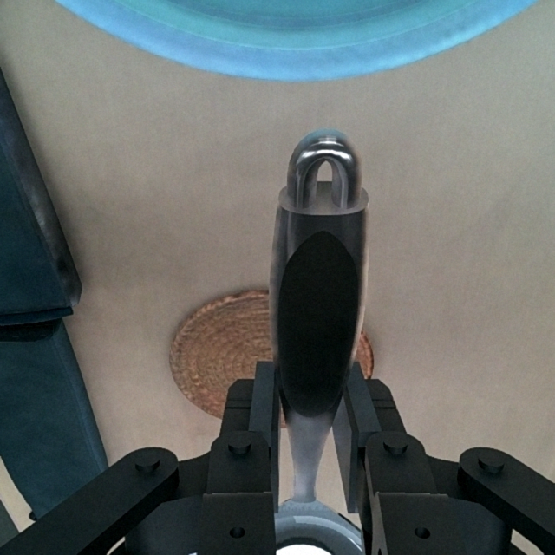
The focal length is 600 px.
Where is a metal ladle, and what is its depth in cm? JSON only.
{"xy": [333, 322], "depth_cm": 10.8}
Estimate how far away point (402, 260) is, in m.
0.387
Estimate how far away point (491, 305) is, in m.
0.414
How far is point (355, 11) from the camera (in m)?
0.214
